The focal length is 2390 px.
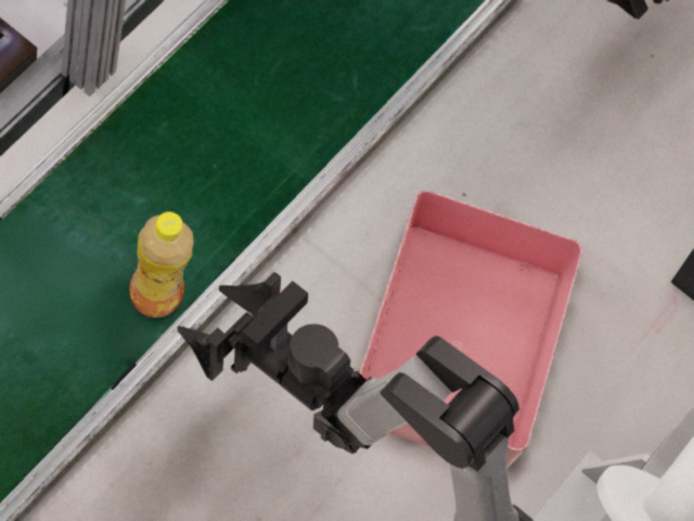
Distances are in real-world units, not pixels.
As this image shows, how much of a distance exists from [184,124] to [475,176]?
1.565ft

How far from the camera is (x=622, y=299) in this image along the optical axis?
333.5 centimetres

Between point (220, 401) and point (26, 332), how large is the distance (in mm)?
331

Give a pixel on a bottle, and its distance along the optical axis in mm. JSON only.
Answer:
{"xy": [162, 261], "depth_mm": 2838}

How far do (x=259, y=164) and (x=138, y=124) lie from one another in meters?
0.17

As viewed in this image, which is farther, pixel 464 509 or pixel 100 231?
pixel 100 231

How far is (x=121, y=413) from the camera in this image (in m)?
3.16

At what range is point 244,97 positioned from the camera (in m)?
3.15

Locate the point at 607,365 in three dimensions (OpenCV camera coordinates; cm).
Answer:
(36.0, 14.4, 329.1)

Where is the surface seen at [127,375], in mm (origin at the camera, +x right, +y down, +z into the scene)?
(-273, 142, 2964)

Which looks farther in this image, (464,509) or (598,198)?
(598,198)

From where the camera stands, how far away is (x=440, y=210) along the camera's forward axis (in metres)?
3.27

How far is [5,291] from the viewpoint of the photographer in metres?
2.98

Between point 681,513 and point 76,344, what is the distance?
950 mm

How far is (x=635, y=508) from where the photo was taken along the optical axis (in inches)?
91.60

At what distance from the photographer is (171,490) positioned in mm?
3124

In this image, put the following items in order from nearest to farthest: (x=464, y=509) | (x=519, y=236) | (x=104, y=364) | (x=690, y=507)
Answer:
(x=690, y=507) < (x=464, y=509) < (x=104, y=364) < (x=519, y=236)

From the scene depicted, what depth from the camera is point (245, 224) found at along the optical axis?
3072 mm
